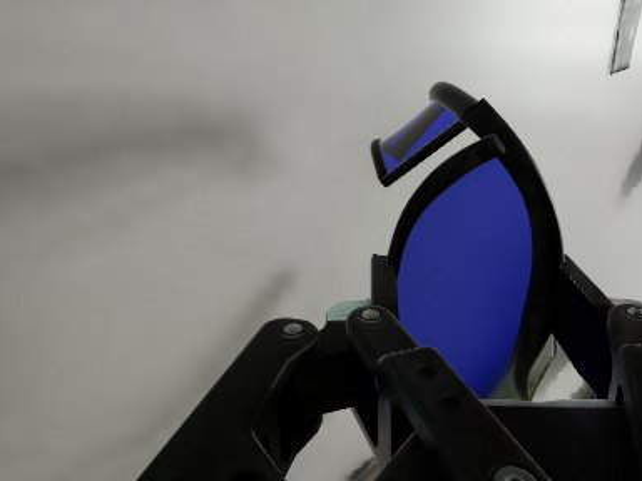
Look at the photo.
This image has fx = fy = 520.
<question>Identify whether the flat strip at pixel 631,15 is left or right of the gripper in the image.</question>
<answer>Right, I think.</answer>
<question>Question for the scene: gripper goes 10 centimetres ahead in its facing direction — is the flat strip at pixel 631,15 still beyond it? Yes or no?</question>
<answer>yes</answer>
